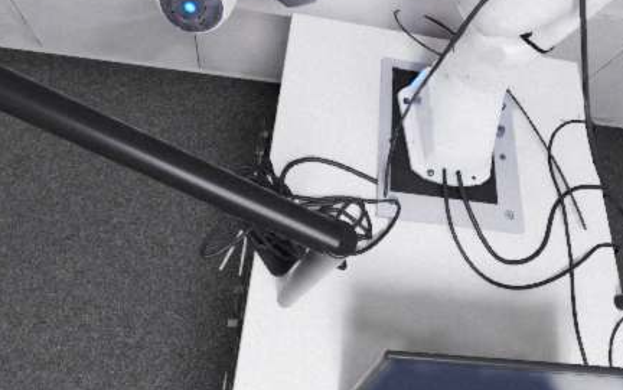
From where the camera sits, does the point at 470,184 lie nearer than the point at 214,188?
no
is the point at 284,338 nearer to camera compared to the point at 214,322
yes
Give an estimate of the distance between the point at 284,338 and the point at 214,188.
approx. 0.433 metres
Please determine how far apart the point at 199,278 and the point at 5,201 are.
approx. 0.579 metres
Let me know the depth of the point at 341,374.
approx. 0.682 metres
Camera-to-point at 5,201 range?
approx. 1.424 metres
